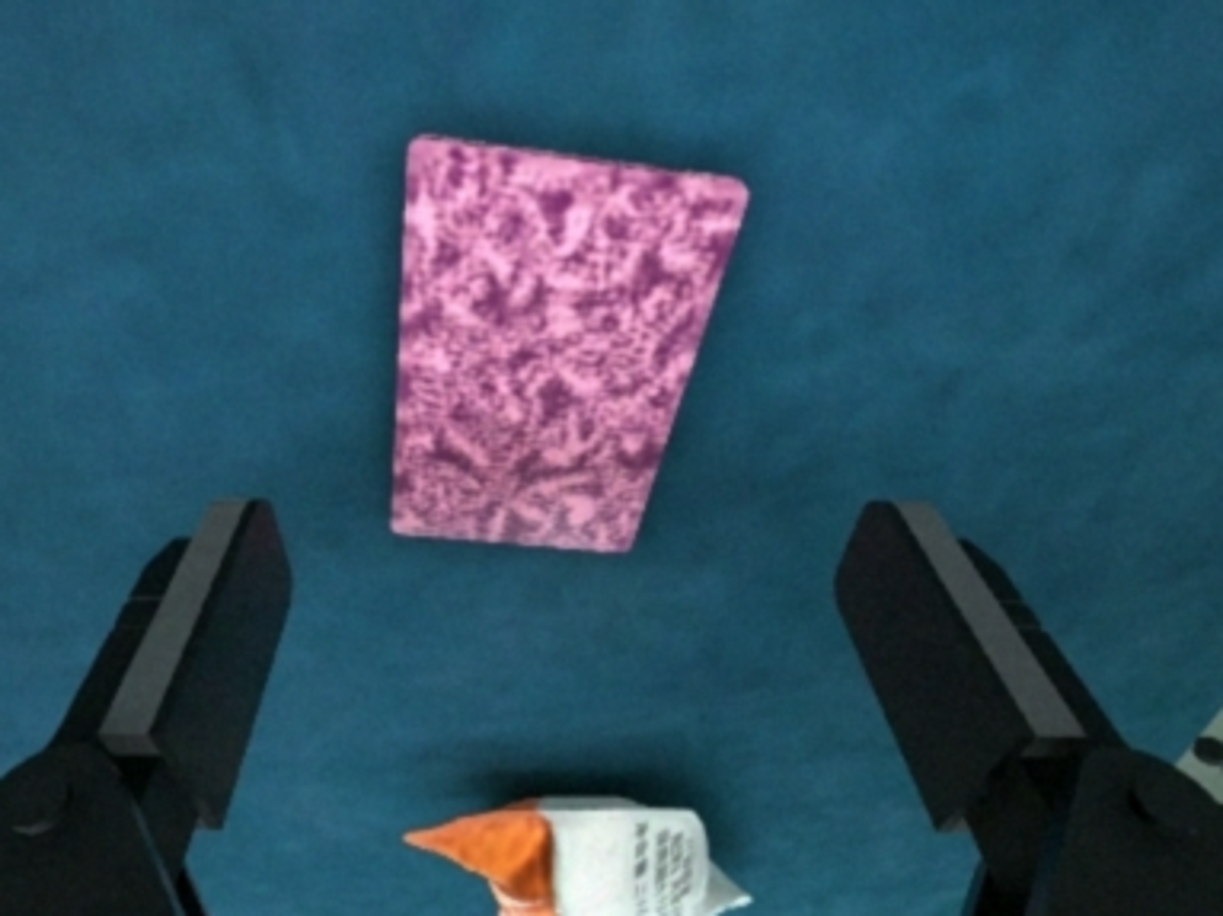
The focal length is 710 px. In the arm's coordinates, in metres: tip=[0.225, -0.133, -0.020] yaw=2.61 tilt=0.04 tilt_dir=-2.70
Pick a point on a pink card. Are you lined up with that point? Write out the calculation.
Pink card: pixel (538, 285)
Spot straight below the gripper: (549, 385)
Gap right in the picture: about -0.003 m
Gap up in the picture: about 0.020 m
Picture right, in the arm's axes = (cos(yaw), sin(yaw)) = (cos(2.61), sin(2.61)) = (-0.862, 0.507)
Picture up, in the arm's axes = (-sin(yaw), cos(yaw)) = (-0.507, -0.862)
Move = gap right * picture right + gap up * picture up = -0.003 * (-0.862, 0.507) + 0.020 * (-0.507, -0.862) = (-0.008, -0.019) m
Target = tip + move = (0.225, -0.133) + (-0.008, -0.019) = (0.217, -0.152) m
Distance to move = sqrt((-0.008)^2 + (-0.019)^2) = 0.021 m
Lined up (within 0.02 m)? 0.021 >= 0.02, so no
